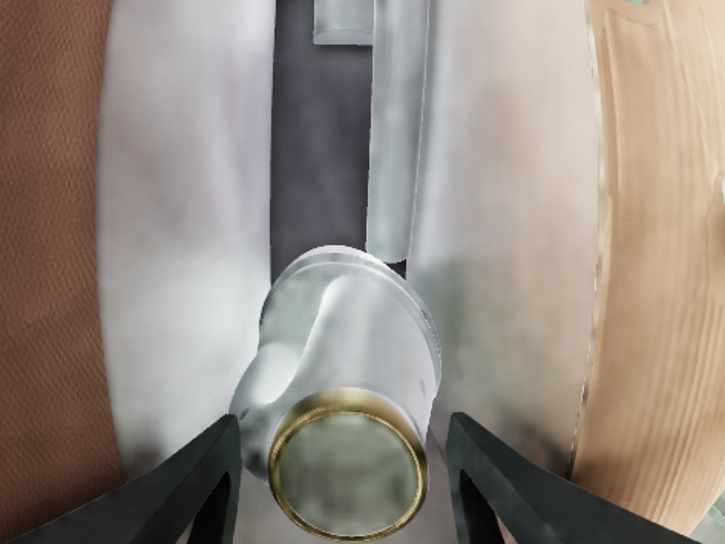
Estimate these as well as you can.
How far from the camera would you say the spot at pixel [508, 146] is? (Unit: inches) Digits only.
4.2

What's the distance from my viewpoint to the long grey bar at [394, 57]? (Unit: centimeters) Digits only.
18.6

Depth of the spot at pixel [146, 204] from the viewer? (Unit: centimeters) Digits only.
8.6

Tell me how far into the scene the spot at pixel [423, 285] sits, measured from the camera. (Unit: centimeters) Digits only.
22.0

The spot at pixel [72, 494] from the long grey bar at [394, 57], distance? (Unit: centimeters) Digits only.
19.9

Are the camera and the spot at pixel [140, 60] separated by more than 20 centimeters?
No

